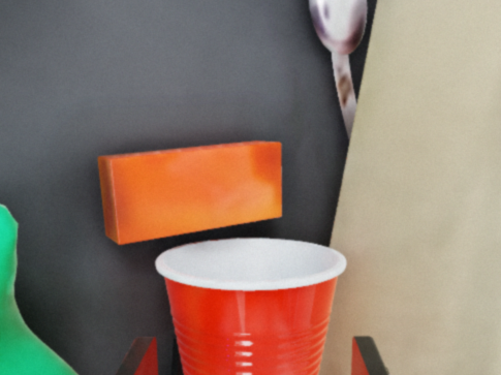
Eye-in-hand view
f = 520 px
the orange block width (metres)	0.034
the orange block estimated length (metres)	0.076
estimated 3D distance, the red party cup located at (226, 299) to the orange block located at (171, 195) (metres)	0.054
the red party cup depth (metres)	0.179
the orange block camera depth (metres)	0.206
